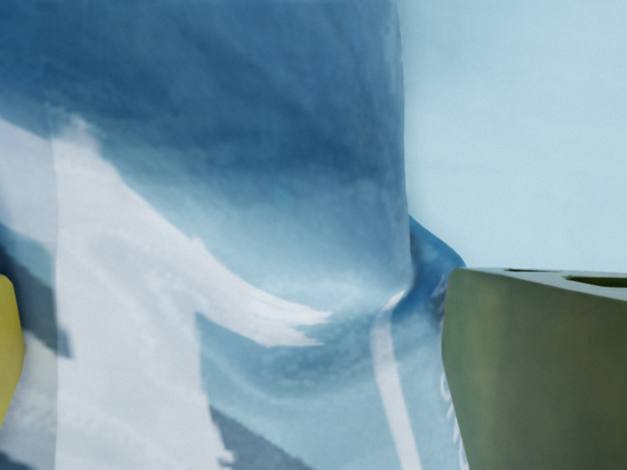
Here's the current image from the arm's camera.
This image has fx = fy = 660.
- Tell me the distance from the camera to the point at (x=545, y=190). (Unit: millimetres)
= 134
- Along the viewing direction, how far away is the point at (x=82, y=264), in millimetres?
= 86
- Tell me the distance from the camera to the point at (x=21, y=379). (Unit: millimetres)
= 89
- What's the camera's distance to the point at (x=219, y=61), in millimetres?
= 85
